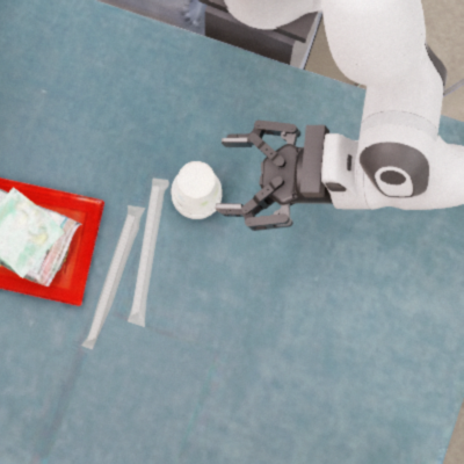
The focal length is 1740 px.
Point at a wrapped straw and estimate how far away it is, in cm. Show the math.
Location: (149, 243)
Endpoints: (136, 324), (161, 178)
Span in the image = sqrt((161 - 136)**2 + (324 - 178)**2) = 148 px
Physical span ~ 21.5 cm
Depth = focal length * physical span / span in the image = 1740 * 21.5 / 148 = 252.8 cm
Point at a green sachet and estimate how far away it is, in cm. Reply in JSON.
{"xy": [19, 229], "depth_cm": 246.1}
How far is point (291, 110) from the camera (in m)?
2.520
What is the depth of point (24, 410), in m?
2.464
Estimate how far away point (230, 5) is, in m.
2.523
